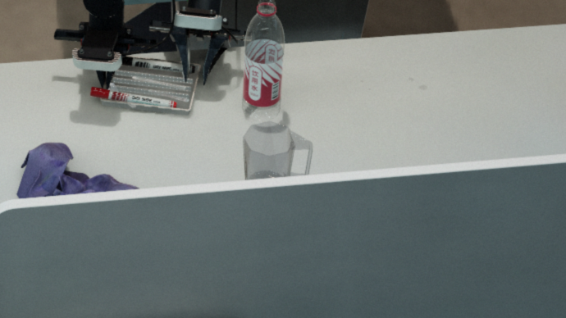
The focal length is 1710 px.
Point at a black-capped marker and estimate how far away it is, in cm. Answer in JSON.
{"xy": [176, 67], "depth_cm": 288.9}
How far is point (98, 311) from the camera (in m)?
2.302
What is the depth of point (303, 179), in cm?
222.1
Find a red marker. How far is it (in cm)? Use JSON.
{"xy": [133, 97], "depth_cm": 281.3}
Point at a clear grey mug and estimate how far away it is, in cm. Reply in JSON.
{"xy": [262, 153], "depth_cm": 269.9}
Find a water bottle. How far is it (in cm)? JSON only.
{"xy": [267, 87], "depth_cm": 276.3}
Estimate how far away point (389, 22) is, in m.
4.247
